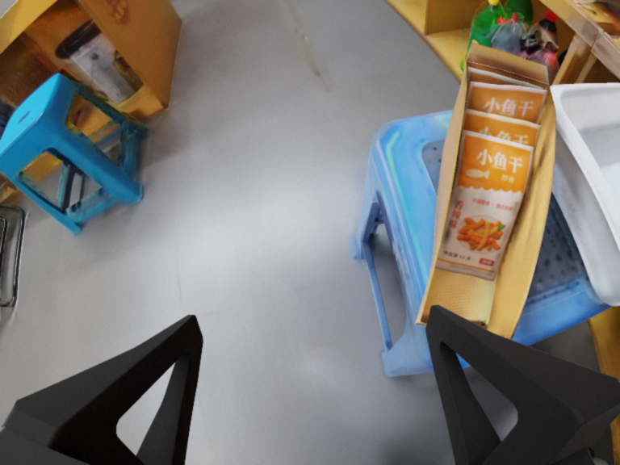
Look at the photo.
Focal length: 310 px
Along the optical axis, the spot at pixel 544,274 is offset behind the orange snack packet at pixel 529,102 by 56 mm.
Along the optical axis, the bright blue stool at pixel 20,144 is offset behind the spot at pixel 413,219 by 326 mm.
Along the optical axis, the spot at pixel 456,283 is offset behind the spot at pixel 144,379 by 184 mm.
Along the optical axis, the spot at pixel 58,112 is offset behind the spot at pixel 520,116 by 460 mm.
From the viewpoint of this photo, the spot at pixel 49,145 is 660 mm away.
Measured in 3D, the distance from the spot at pixel 144,379 to the orange snack packet at pixel 529,102 is 274 mm.
